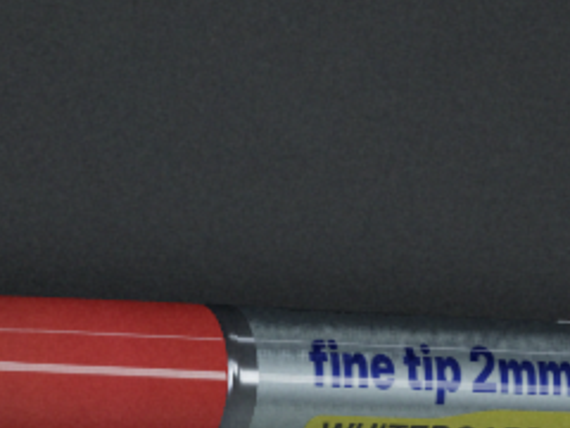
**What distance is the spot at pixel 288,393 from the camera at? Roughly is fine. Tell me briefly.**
0.40 meters.

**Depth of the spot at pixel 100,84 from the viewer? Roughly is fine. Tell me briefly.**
Around 0.41 meters.

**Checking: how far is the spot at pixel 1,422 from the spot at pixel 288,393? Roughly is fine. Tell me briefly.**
Best guess: 0.04 meters.

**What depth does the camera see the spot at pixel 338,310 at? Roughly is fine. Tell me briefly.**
Roughly 0.41 meters.

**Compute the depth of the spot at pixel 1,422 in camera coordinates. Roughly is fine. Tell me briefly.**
Around 0.39 meters.

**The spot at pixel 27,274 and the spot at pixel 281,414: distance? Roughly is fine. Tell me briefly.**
Around 0.03 meters, point to point.

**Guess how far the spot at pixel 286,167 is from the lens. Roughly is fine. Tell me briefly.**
I'd say 0.42 meters.

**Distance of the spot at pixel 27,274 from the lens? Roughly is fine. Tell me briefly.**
Roughly 0.41 meters from the viewpoint.

